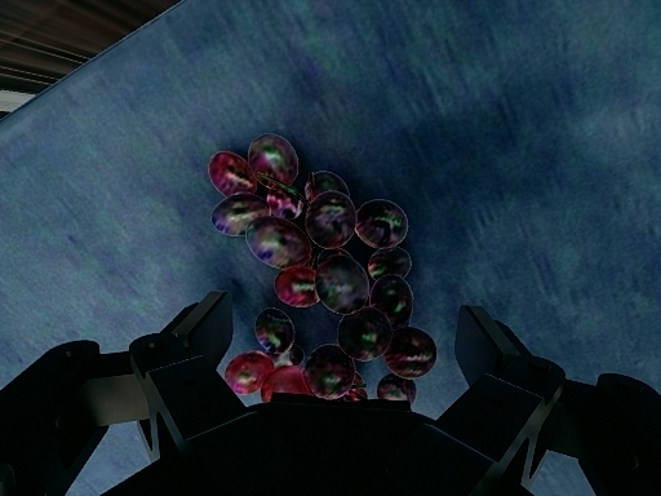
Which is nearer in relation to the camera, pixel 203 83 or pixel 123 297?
pixel 203 83

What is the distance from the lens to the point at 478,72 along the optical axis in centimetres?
13.8

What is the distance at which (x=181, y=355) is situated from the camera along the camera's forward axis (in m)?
0.098

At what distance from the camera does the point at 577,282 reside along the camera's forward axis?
0.157m

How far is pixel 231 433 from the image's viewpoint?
6.3cm

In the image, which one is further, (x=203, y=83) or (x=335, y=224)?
(x=203, y=83)

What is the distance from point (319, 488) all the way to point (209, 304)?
8.1cm

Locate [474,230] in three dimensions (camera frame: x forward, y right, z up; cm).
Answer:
(15.4, 5.7, 0.7)

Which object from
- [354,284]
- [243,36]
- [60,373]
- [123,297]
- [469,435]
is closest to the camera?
[469,435]

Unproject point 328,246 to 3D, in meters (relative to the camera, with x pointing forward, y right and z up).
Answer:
(0.126, -0.001, 0.001)

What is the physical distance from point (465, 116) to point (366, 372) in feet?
0.373

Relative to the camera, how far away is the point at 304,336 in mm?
170

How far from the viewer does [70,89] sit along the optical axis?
14.8 centimetres

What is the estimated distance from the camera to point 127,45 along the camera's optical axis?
0.143 m

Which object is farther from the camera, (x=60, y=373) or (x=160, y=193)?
(x=160, y=193)

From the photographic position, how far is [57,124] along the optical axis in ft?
0.497

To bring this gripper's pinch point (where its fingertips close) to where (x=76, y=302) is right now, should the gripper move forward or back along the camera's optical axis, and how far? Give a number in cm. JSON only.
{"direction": "forward", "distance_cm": 1.9}

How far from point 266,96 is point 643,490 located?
15.1 cm

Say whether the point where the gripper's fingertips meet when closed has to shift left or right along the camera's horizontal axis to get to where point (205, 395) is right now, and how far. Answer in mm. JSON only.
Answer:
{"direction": "left", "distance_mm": 30}

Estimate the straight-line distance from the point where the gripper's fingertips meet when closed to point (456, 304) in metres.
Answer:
0.048

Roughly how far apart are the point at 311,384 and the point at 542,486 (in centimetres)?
13.7

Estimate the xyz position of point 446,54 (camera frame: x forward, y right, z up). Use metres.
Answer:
(0.137, 0.041, 0.068)

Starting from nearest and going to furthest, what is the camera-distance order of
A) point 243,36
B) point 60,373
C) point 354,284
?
point 60,373, point 354,284, point 243,36

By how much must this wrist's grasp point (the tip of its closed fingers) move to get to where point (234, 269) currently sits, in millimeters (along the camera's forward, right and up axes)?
(10, -46, 17)

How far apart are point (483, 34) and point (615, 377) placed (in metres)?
0.115

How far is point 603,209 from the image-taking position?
14.9 centimetres

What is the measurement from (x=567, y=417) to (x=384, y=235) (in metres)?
0.070
